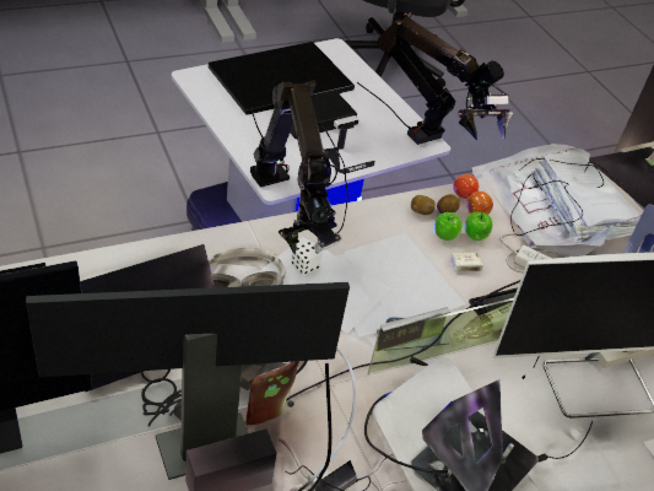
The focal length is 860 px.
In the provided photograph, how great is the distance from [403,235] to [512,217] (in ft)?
1.146

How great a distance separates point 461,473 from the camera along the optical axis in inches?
69.80

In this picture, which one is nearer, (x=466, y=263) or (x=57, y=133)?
(x=466, y=263)

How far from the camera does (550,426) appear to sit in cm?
204.6

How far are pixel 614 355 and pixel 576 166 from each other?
697 millimetres

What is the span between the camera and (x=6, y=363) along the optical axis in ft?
5.429

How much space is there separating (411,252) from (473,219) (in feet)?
0.669

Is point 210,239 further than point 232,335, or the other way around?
point 210,239

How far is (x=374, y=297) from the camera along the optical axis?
2.266 metres

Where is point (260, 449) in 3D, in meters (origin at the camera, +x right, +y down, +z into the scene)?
(-0.136, 0.420, 1.760)

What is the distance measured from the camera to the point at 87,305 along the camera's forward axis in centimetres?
146.7

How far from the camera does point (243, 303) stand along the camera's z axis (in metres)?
1.536

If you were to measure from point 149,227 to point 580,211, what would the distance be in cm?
171.5

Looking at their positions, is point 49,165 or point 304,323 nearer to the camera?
point 304,323

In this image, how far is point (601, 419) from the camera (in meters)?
2.082

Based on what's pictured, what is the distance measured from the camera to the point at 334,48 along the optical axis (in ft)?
10.346

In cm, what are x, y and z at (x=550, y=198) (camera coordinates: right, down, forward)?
(67.4, -14.3, 259.8)
